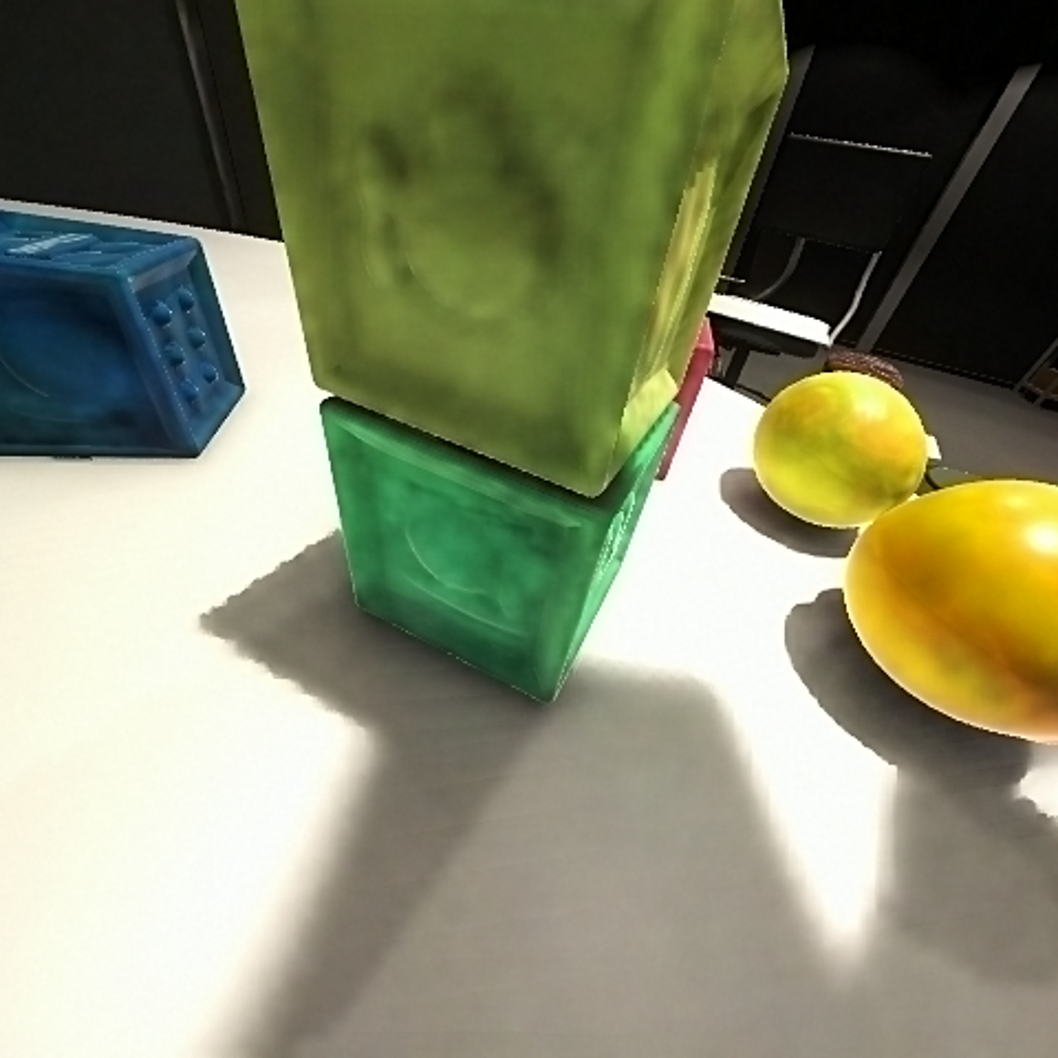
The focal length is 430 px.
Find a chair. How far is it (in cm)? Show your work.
Position in the image: (858, 188)
Edge pixels: (765, 194), (880, 253)
Size in pixels = √((880 - 765)² + (253 - 194)²) = 129 px
Physical size ≈ 44.2 cm
Depth = focal length × physical size / size in pixels = 430 × 44.2 / 129 = 147.3 cm
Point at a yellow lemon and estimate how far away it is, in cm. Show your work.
Position in the image: (845, 474)
Edge pixels: (839, 373), (839, 526)
Size in pixels = 526 - 373 = 153 px
Physical size ≈ 5.3 cm
Depth = focal length × physical size / size in pixels = 430 × 5.3 / 153 = 14.9 cm
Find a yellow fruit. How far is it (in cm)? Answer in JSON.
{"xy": [1001, 651], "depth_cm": 8.1}
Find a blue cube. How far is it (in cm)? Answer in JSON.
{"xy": [12, 329], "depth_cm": 10.9}
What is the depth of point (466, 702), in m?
0.092
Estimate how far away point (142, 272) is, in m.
0.114
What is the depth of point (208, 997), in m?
0.056
